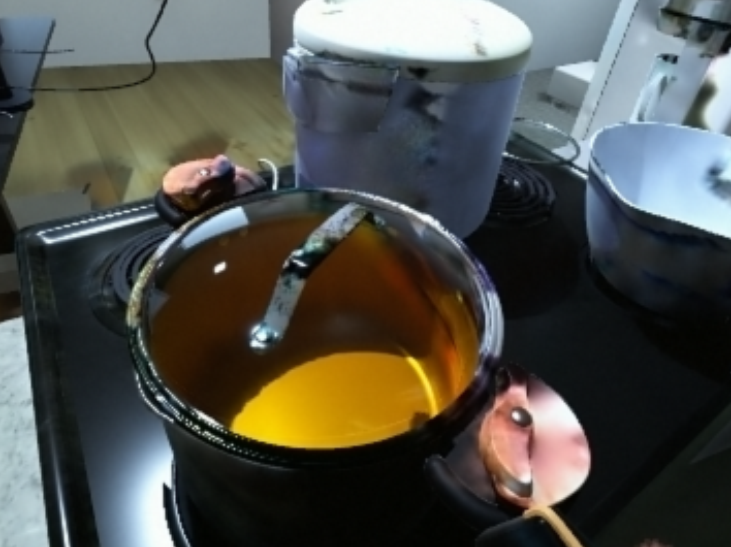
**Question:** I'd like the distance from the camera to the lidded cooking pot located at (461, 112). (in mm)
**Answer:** Depth: 423 mm.

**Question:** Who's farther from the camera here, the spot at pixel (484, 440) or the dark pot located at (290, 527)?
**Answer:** I'd go with the dark pot located at (290, 527).

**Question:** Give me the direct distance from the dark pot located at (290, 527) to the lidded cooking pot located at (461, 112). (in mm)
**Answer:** Straight line: 346 mm.

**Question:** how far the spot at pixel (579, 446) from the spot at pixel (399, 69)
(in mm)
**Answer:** About 308 mm, straight-line.

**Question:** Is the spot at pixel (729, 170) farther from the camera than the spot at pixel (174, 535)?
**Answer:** Yes.

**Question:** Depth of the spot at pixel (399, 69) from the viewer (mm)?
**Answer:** Somewhere near 389 mm.

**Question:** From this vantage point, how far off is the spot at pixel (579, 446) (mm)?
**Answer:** The camera is 231 mm from the spot at pixel (579, 446).

